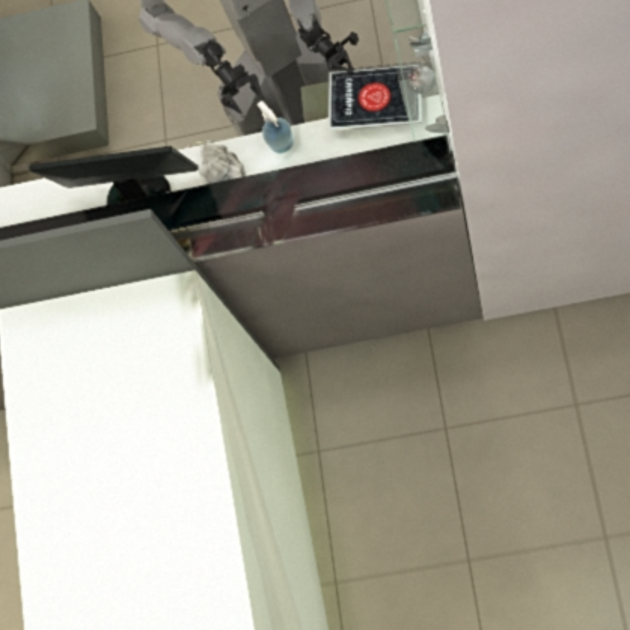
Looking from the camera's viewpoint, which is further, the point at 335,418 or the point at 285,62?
the point at 335,418

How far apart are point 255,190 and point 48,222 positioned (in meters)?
0.709

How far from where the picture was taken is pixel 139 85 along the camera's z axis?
17.113 ft

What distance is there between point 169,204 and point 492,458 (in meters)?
1.647

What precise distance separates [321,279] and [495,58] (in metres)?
1.366

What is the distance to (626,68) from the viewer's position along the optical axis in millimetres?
2811

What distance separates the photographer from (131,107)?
5181 mm

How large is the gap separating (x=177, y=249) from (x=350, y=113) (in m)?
0.748

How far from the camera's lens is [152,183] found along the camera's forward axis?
3684mm

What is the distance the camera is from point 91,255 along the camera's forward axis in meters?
3.320

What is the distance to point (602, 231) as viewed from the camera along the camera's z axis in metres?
3.773

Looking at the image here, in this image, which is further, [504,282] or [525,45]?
[504,282]

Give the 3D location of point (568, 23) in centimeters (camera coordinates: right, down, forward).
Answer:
(61.0, -70.1, 259.4)

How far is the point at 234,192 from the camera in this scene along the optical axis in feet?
11.680

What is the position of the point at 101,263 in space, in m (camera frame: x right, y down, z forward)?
(-0.655, -0.160, 3.378)

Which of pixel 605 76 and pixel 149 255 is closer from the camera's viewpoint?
pixel 605 76

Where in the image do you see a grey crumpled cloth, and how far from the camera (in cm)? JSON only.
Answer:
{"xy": [225, 169], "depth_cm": 362.3}

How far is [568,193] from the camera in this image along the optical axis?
3.461 meters

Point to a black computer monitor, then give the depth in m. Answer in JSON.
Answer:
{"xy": [140, 175], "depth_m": 3.500}
